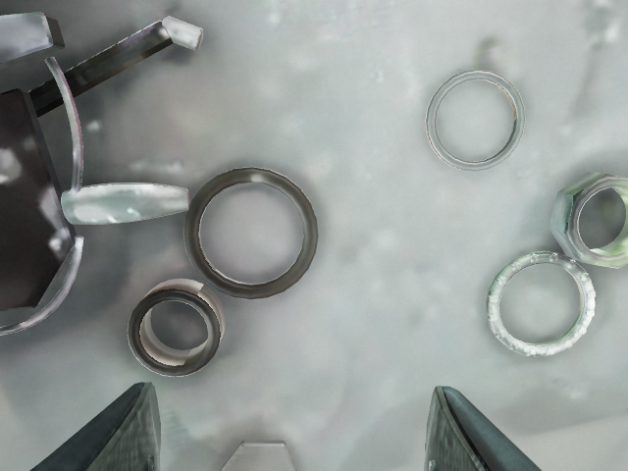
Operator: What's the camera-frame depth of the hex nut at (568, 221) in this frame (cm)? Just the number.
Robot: 17.3
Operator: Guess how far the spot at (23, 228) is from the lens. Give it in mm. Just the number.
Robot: 159
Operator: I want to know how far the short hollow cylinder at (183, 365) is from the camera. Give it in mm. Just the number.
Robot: 175
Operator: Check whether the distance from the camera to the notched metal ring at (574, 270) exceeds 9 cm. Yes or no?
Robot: yes
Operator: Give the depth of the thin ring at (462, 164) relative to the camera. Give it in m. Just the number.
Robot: 0.178
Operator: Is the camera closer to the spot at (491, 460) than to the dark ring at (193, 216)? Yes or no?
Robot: yes
